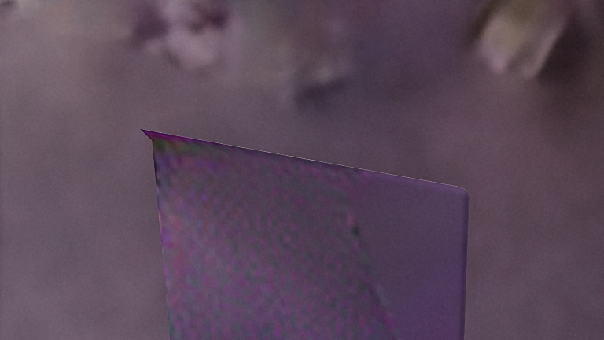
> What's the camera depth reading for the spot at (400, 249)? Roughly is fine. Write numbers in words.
Nine centimetres
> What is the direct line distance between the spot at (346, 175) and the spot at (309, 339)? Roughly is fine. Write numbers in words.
Three centimetres
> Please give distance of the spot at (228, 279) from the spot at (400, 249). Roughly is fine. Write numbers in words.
Three centimetres
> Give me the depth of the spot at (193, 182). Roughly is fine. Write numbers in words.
Nine centimetres
